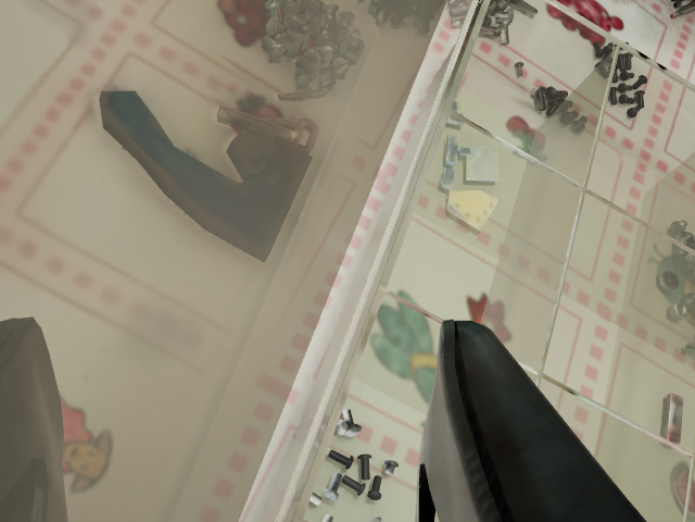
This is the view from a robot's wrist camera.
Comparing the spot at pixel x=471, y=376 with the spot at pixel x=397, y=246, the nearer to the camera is the spot at pixel x=471, y=376.
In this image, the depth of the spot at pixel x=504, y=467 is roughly 6.0 centimeters.
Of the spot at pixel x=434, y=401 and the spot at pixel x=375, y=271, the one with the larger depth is the spot at pixel x=375, y=271.
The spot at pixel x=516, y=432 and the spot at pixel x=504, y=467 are 0.5 centimeters apart.
